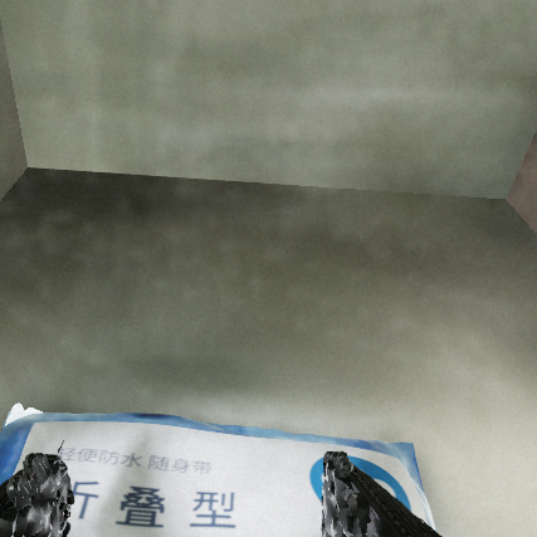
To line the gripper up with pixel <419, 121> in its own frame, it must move 36 millimetres up.
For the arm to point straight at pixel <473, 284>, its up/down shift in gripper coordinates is 26 millimetres down.
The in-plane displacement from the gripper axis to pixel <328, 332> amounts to 51 millimetres right and 30 millimetres down.
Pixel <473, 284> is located 195 millimetres from the end effector's fingertips.
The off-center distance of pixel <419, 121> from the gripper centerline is 120 millimetres right.
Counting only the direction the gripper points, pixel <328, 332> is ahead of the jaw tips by 111 millimetres.
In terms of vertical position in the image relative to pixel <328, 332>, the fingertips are further down.
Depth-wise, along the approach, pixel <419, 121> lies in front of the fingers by 231 millimetres.
